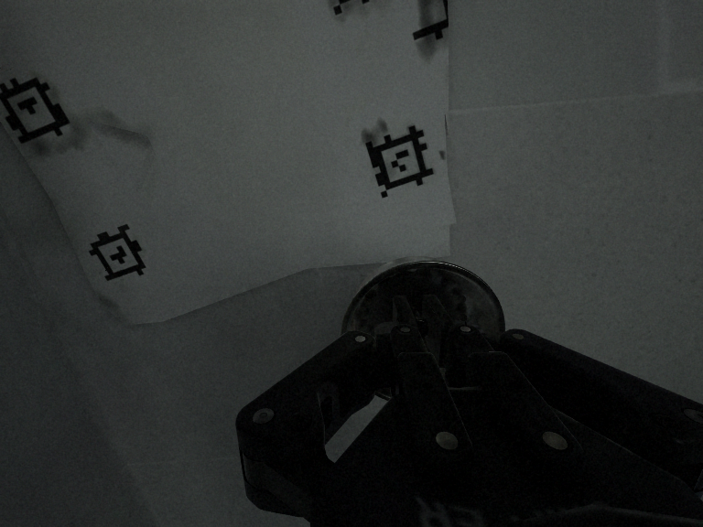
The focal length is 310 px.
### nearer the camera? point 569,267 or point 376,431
point 376,431

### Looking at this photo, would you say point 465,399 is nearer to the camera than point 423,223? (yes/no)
yes

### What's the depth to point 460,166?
21.9 centimetres

